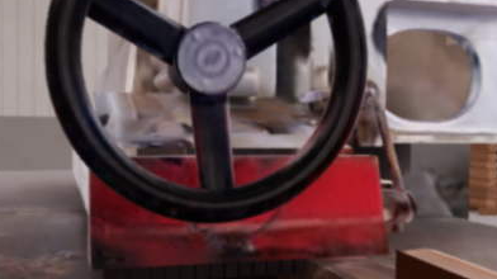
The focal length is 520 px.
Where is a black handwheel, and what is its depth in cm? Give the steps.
Position in the image: (208, 55)
Edge pixels: (43, 58), (368, 58)
Size in the image = 368 − 43 = 325 px
Actual size ≈ 22.2 cm
Distance = focal length × actual size ÷ size in the image = 520 × 22.2 ÷ 325 = 35.5 cm
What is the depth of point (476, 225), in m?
0.788
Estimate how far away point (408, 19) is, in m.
0.643
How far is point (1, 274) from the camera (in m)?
0.501
